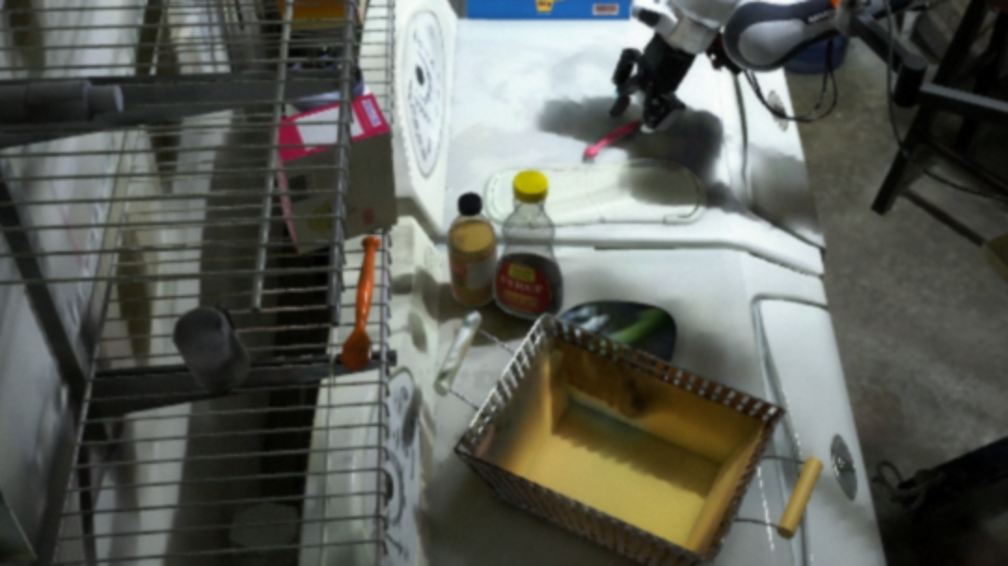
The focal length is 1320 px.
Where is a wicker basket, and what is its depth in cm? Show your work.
Position in the image: (695, 449)
Edge pixels: (437, 375), (800, 521)
Size in pixels = sqrt((800 - 437)^2 + (521 - 375)^2) = 391 px
Real size ≈ 44.5 cm
Depth = focal length * real size / size in pixels = 1320 * 44.5 / 391 = 150.2 cm
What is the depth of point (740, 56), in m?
1.797
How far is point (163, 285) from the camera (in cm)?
177.0
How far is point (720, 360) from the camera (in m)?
1.748
